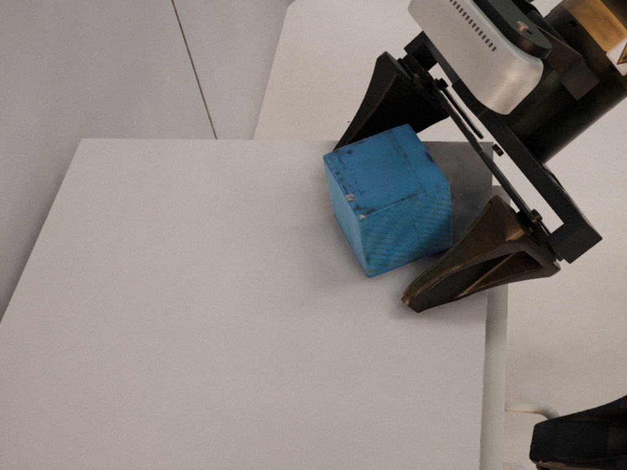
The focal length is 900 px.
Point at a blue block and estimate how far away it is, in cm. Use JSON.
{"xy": [381, 227], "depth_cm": 45.1}
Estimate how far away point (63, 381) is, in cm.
46.5
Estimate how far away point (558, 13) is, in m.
0.44
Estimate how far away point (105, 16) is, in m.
0.67
